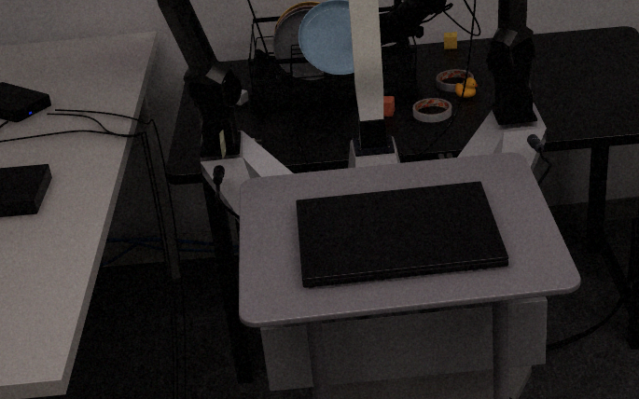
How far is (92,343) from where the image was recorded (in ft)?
9.176

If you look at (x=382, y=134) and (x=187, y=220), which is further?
(x=187, y=220)

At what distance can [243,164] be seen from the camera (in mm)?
2015

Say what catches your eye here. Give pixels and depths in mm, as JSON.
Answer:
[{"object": "black case", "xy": [7, 196], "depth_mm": 1929}, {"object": "laptop computer", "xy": [377, 240], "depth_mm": 1590}, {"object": "small computer", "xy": [26, 105], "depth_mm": 2296}]

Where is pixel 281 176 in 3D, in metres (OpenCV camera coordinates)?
(-0.070, -0.042, 1.831)

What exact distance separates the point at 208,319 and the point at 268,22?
0.845m

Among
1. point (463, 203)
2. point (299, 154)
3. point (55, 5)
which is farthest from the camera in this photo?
point (55, 5)

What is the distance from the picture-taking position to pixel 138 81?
2.428 m

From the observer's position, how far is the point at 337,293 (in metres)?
1.522

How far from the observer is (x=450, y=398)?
1793 millimetres

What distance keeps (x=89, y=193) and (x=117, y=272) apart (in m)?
1.139

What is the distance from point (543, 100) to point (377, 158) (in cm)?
57.8

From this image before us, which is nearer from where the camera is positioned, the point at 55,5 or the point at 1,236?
the point at 1,236

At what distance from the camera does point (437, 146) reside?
2.199 metres

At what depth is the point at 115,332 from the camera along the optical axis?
283.1 cm

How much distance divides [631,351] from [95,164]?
142.9 cm

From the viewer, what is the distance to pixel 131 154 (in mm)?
2918

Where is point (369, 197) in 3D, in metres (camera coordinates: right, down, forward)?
(0.086, -0.004, 1.701)
